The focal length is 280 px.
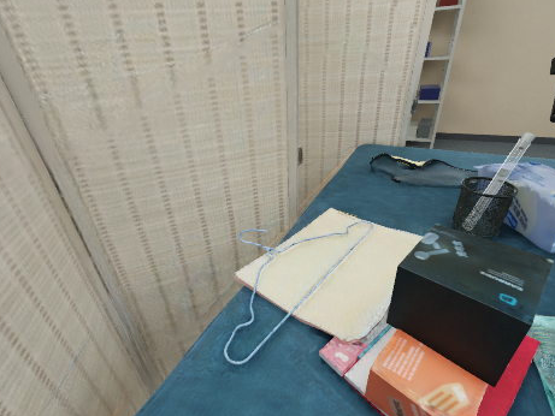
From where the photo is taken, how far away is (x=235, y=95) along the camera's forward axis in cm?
56.4

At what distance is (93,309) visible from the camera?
0.582 m

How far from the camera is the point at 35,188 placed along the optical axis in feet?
1.532

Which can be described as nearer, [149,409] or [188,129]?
[149,409]

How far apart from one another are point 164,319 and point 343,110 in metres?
0.937

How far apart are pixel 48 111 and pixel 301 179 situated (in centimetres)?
91.8

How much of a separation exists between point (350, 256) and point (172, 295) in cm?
47.6

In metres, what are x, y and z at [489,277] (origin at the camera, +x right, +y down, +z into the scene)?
(0.194, 0.064, 0.253)

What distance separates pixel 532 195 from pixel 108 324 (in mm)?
913

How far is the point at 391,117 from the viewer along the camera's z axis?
1.068 m

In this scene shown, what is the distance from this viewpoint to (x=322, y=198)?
737 mm

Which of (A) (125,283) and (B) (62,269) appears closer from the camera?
(B) (62,269)

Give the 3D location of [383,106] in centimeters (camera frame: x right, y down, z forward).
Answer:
(39.7, -37.9, 105.5)

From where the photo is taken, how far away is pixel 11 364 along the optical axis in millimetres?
353

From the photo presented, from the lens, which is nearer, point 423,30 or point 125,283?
point 125,283

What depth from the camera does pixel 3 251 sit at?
0.374m

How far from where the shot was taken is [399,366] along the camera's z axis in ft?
0.887
